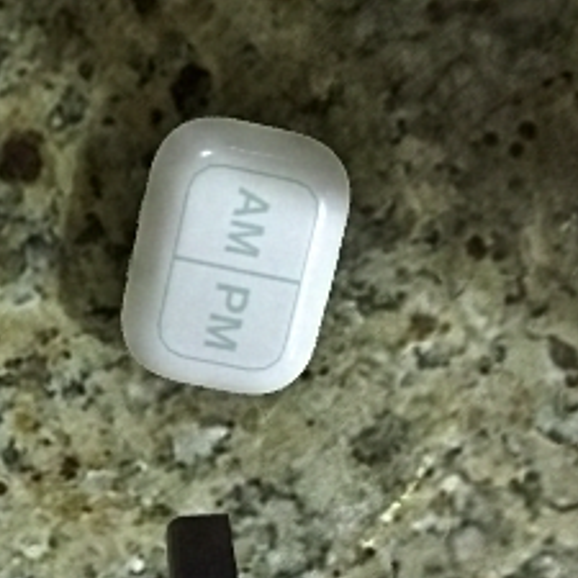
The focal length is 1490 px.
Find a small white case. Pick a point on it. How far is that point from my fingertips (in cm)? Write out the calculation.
Where the fingertips would meet: pixel (477, 574), depth ≈ 17.2 cm
Small white case: pixel (247, 299), depth ≈ 32.7 cm
Ahead = object depth - fingertip depth = 32.7 - 17.2 = 15.5 cm
Right of the fingertips ≈ -2.3 cm
Down from the fingertips ≈ -4.8 cm
Straight-line distance = √(ahead² + right² + down²) = √(15.5² + (-2.3)² + (-4.8)²) = 16.4 cm
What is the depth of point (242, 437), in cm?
36.2
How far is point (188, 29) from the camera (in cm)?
32.8
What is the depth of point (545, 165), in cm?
34.3
